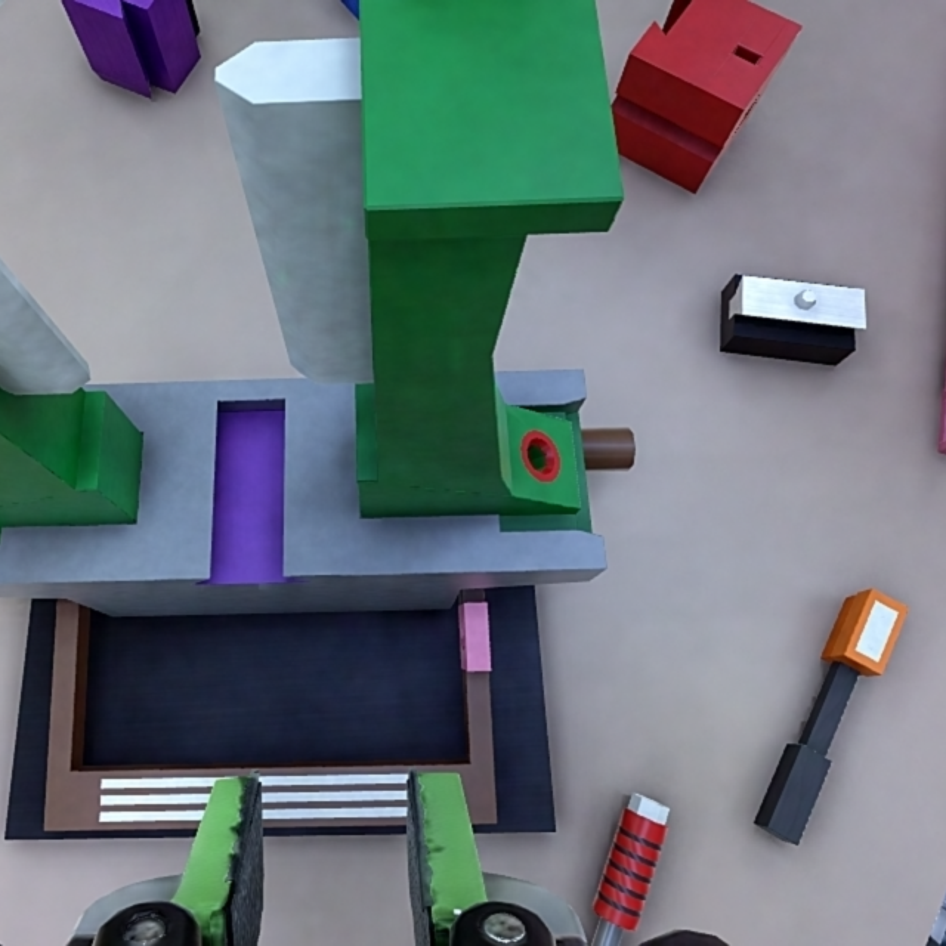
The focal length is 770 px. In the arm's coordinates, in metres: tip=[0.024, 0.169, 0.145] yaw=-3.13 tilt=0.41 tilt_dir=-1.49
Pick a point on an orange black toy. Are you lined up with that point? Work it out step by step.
Orange black toy: pixel (865, 651)
Going straight down, the gripper lands at: (363, 773)
Gap right in the picture ≈ 0.193 m
Gap up in the picture ≈ 0.043 m
Picture right, in the arm's axes = (cos(yaw), sin(yaw)) = (cos(-3.13), sin(-3.13)) = (-1.000, -0.012)
Picture up, in the arm's axes = (-sin(yaw), cos(yaw)) = (0.012, -1.000)
Move = gap right * picture right + gap up * picture up = 0.193 * (-1.000, -0.012) + 0.043 * (0.012, -1.000) = (-0.192, -0.045) m
New position = tip + move = (0.024, 0.169) + (-0.192, -0.045) = (-0.168, 0.124) m
Length of the move = sqrt((-0.192)^2 + (-0.045)^2) = 0.197 m
Lined up (within 0.02 m)? 0.197 >= 0.02, so no
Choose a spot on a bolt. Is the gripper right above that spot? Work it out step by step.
Bolt: pixel (634, 827)
Going straight down, the gripper lands at: (363, 773)
Gap right in the picture ≈ 0.099 m
Gap up in the picture ≈ -0.019 m
Picture right, in the arm's axes = (cos(yaw), sin(yaw)) = (cos(-3.13), sin(-3.13)) = (-1.000, -0.012)
Picture up, in the arm's axes = (-sin(yaw), cos(yaw)) = (0.012, -1.000)
Move = gap right * picture right + gap up * picture up = 0.099 * (-1.000, -0.012) + (-0.019) * (0.012, -1.000) = (-0.099, 0.018) m
New position = tip + move = (0.024, 0.169) + (-0.099, 0.018) = (-0.075, 0.187) m
Length of the move = sqrt((-0.099)^2 + 0.018^2) = 0.101 m
Lined up (within 0.02 m)? 0.101 >= 0.02, so no
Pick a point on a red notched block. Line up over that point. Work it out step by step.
Red notched block: pixel (691, 107)
Going straight down, the gripper lands at: (363, 773)
Gap right in the picture ≈ 0.149 m
Gap up in the picture ≈ 0.278 m
Picture right, in the arm's axes = (cos(yaw), sin(yaw)) = (cos(-3.13), sin(-3.13)) = (-1.000, -0.012)
Picture up, in the arm's axes = (-sin(yaw), cos(yaw)) = (0.012, -1.000)
Move = gap right * picture right + gap up * picture up = 0.149 * (-1.000, -0.012) + 0.278 * (0.012, -1.000) = (-0.146, -0.280) m
New position = tip + move = (0.024, 0.169) + (-0.146, -0.280) = (-0.122, -0.111) m
Length of the move = sqrt((-0.146)^2 + (-0.280)^2) = 0.316 m
Already lined up (within 0.02 m)? 0.316 >= 0.02, so no
